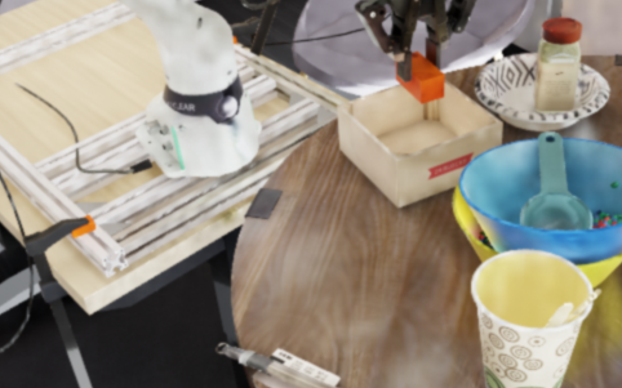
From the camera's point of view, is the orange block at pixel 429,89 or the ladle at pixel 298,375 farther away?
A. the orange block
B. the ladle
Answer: A
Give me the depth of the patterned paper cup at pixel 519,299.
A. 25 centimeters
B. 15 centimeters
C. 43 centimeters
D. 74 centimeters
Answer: D
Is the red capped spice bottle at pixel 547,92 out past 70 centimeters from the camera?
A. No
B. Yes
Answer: B
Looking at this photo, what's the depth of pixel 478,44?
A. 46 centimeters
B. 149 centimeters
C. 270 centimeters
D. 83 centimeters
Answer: C
